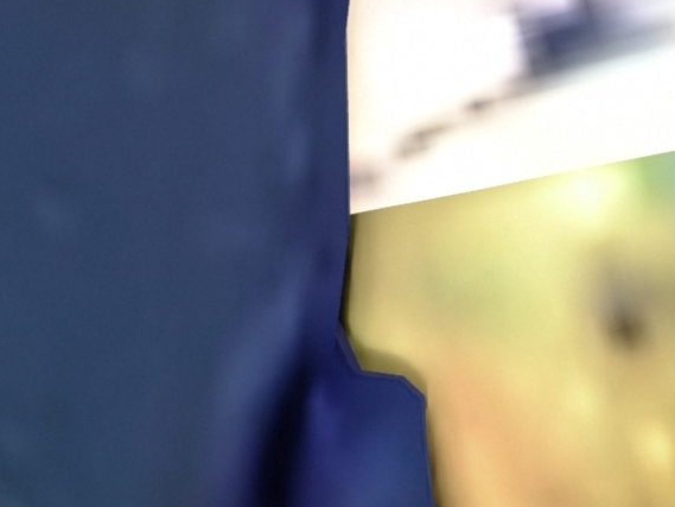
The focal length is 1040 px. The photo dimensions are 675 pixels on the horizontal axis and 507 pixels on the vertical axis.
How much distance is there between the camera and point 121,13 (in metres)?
0.178

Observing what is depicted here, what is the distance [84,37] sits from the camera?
0.180 metres

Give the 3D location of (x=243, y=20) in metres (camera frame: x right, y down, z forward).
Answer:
(-0.017, -0.041, 0.182)

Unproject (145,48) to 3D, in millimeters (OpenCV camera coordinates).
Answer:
(-34, -36, 178)

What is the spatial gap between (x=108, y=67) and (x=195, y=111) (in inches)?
0.68

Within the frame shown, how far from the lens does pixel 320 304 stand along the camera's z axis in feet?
0.638

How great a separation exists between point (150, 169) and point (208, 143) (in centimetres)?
1.1

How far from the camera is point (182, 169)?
182 mm

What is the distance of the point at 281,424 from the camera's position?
7.63 inches

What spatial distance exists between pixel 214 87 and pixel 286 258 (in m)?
0.034

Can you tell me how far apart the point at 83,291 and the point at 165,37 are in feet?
0.157

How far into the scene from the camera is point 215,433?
0.190 m

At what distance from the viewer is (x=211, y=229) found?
7.29 inches

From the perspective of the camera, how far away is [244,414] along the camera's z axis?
19.1 centimetres

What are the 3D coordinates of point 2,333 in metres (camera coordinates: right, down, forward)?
(-0.063, 0.015, 0.191)

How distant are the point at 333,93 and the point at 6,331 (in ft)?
0.248

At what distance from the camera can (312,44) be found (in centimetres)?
18.7

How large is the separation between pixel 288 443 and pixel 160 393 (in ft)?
0.084
